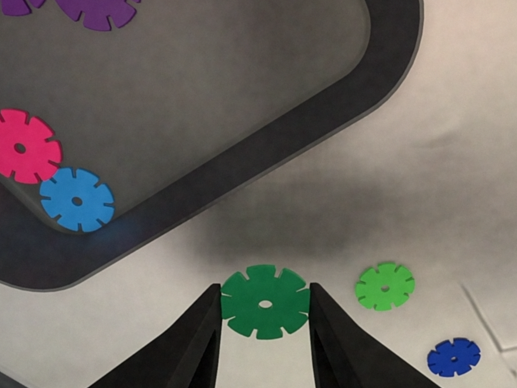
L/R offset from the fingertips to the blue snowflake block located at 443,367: Right: 0.11 m
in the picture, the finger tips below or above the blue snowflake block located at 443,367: Above
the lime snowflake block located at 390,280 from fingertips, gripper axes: Right: 0.07 m, then down: 0.04 m, then forward: 0.05 m
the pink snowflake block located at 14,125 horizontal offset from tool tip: Left: 0.10 m
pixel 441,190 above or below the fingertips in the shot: Above
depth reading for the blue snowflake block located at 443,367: 0.21 m
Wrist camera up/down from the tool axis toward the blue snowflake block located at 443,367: Down
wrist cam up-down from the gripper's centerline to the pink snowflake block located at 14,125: Up: 0.05 m
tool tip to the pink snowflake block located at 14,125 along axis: 0.05 m
